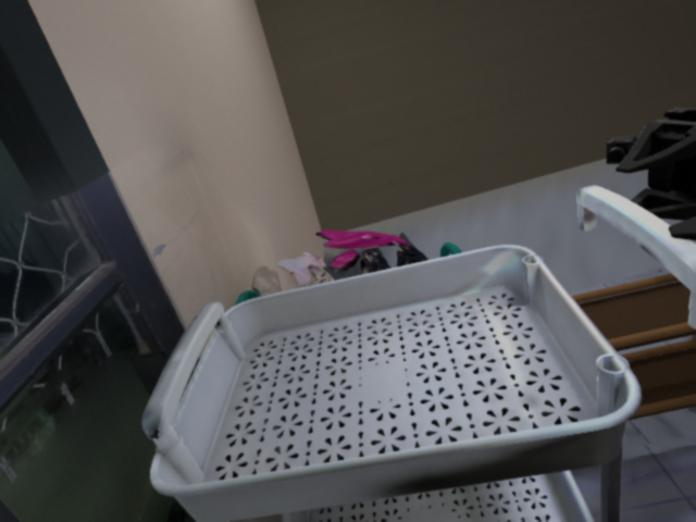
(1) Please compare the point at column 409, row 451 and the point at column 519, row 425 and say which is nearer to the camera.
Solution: The point at column 409, row 451
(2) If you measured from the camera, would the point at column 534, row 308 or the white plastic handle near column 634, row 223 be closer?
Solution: The white plastic handle near column 634, row 223
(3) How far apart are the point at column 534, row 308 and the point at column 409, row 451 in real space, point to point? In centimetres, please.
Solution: 25.8 cm
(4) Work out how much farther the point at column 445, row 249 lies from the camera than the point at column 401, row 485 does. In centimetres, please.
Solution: 76.3 cm
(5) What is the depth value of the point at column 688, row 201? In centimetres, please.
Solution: 42.7 cm
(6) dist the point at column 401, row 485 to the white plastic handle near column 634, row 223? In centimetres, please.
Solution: 27.2 cm
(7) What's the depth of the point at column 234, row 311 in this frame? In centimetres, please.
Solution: 56.0 cm
